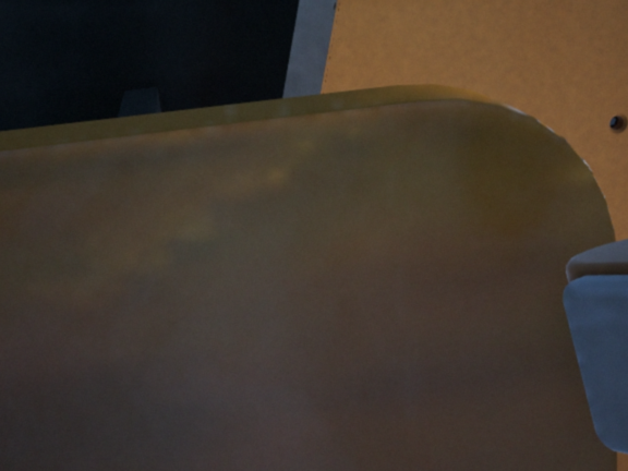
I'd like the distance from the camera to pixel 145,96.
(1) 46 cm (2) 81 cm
(2) 81 cm
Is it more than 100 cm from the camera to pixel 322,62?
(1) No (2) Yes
(1) No
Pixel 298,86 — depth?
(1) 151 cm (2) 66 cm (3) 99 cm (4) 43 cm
(2) 66 cm
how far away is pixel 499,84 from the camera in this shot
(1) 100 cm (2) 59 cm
(2) 59 cm
